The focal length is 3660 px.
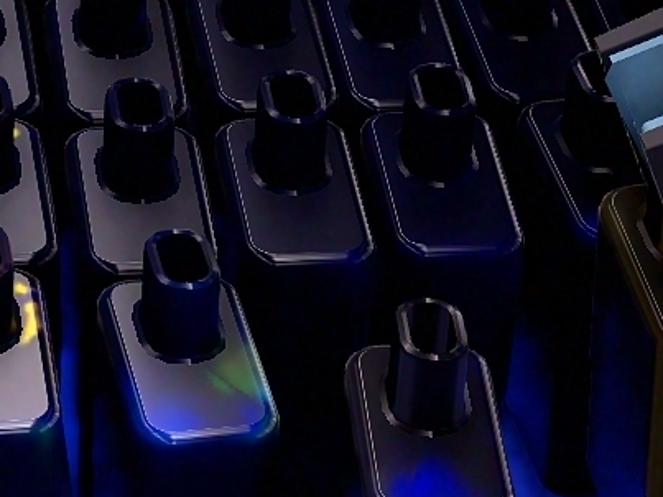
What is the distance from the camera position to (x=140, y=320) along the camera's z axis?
58.4 cm

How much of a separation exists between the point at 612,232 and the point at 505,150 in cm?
6.2

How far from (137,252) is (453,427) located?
0.217 feet

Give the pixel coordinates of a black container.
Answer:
(162, 487)

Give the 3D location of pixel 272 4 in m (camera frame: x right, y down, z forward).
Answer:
(-0.011, -0.043, 0.650)

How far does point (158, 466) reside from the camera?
1.851 feet

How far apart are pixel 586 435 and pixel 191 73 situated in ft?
0.322

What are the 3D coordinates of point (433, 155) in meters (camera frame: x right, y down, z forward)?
(0.017, -0.016, 0.619)

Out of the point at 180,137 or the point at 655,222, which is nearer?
the point at 655,222

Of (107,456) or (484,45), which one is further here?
(484,45)

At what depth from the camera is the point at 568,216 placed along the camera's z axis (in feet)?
2.026

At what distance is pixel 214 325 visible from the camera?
578mm

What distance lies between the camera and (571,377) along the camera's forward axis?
0.629 metres

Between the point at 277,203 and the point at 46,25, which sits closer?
the point at 277,203

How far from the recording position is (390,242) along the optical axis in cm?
61.0

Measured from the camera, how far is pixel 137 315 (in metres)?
0.586

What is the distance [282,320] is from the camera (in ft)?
1.995

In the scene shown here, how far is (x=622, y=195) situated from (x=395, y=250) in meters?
0.039
